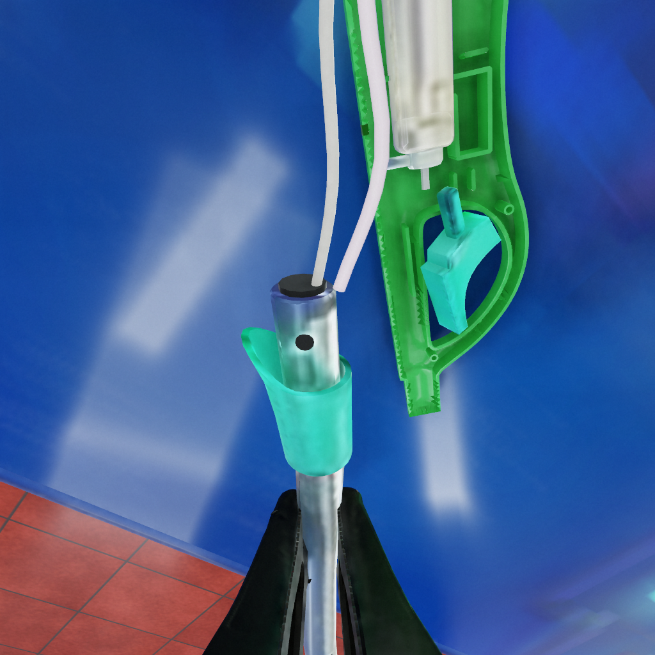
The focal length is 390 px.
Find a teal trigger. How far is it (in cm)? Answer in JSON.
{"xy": [452, 261], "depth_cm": 10.8}
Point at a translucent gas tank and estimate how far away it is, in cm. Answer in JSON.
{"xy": [405, 22], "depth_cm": 8.6}
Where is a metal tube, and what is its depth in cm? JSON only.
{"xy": [302, 309], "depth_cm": 5.8}
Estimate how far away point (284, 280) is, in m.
0.06
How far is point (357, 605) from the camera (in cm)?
6.0
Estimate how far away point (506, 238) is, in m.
0.11
